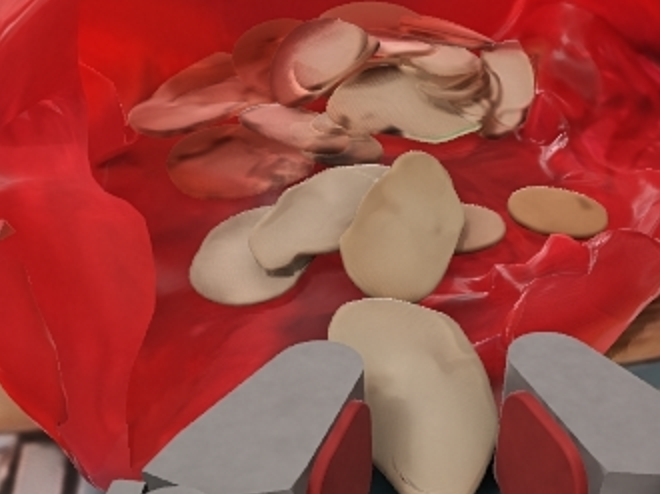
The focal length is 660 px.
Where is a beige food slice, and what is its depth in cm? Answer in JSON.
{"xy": [411, 241], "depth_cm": 21.2}
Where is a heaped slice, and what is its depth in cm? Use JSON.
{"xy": [311, 39], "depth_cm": 28.6}
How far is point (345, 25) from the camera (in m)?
0.276
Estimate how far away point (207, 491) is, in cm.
10.4
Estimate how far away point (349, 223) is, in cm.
22.2
